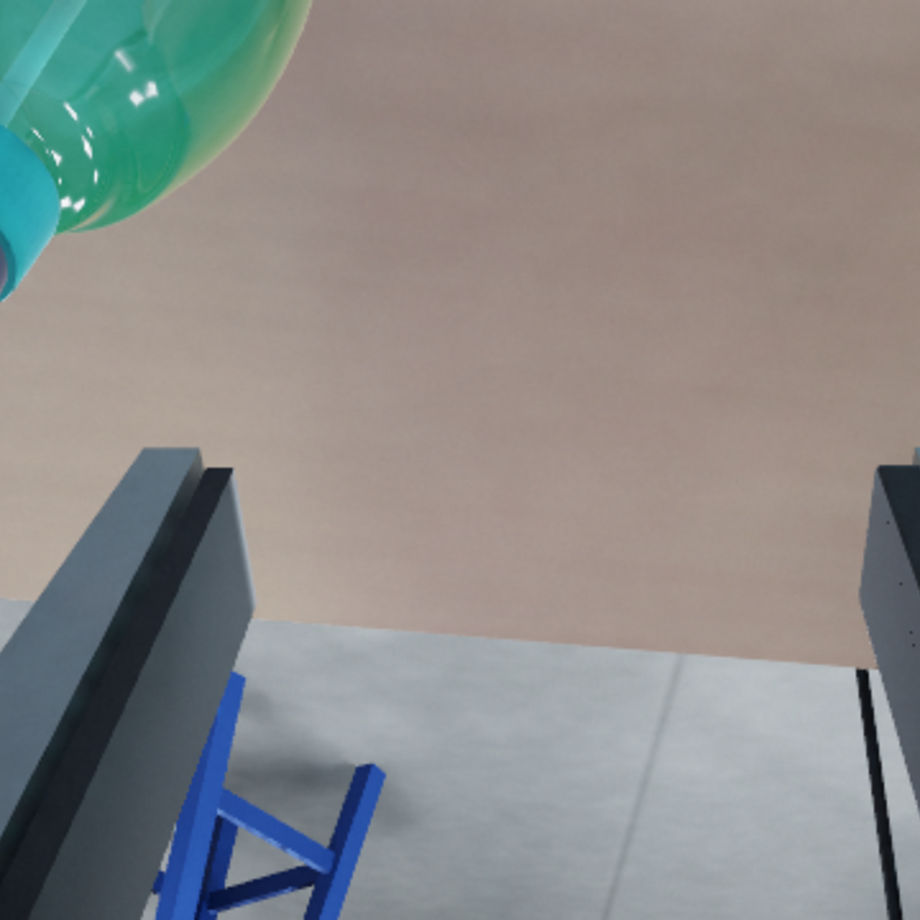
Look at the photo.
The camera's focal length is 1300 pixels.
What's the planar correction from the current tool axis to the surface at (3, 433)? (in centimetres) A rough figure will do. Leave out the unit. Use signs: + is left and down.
(20, 16)
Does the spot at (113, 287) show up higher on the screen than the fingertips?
yes
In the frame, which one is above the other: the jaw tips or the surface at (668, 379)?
the surface at (668, 379)
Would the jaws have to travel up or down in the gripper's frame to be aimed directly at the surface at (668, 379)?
down
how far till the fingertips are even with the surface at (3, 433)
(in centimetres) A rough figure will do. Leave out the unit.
30
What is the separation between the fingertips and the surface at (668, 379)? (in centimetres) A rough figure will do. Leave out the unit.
32
